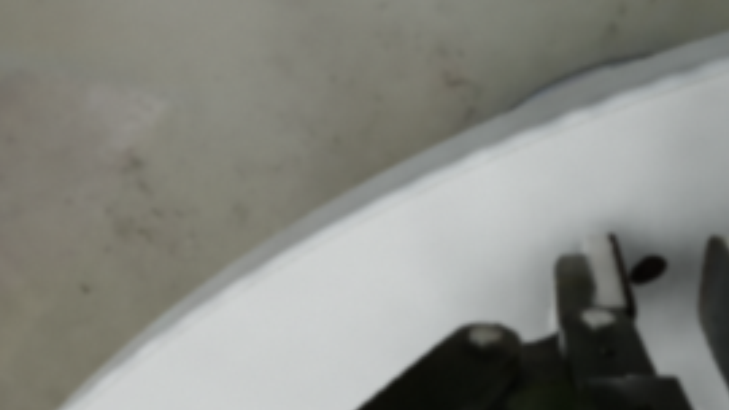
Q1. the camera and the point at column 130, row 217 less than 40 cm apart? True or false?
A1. false

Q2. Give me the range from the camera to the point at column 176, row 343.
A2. About 19.7 cm from the camera.

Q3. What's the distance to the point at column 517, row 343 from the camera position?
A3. Depth: 11.5 cm.

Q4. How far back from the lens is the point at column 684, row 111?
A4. About 15.4 cm from the camera.

